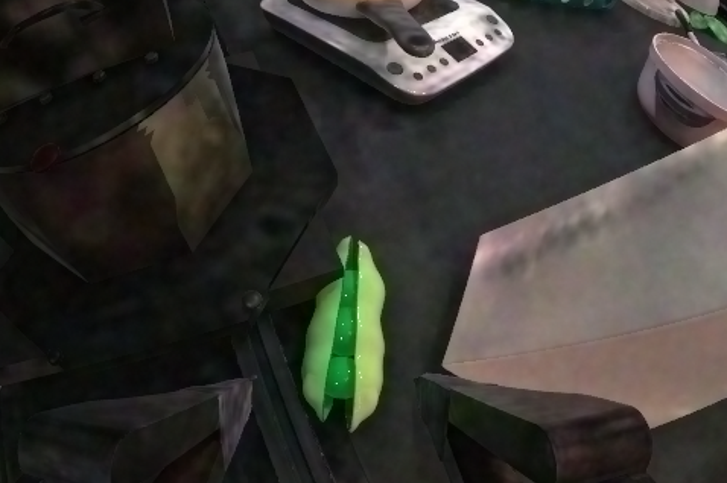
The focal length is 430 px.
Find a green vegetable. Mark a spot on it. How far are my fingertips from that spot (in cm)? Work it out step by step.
Where the fingertips would meet: at (334, 385), depth: about 13.1 cm
Green vegetable: at (342, 301), depth: about 19.2 cm
Ahead = object depth - fingertip depth = 19.2 - 13.1 = 6.1 cm
Right of the fingertips: about 0.3 cm
Down from the fingertips: about -1.6 cm
Total distance = sqrt(ahead^2 + right^2 + down^2) = sqrt(6.1^2 + 0.3^2 + (-1.6)^2) = 6.3 cm
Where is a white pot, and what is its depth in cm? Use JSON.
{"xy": [668, 87], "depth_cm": 25.8}
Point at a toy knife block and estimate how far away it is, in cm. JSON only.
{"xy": [569, 286], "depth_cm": 13.8}
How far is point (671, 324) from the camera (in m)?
0.094
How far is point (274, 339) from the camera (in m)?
0.182
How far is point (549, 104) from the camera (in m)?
0.306
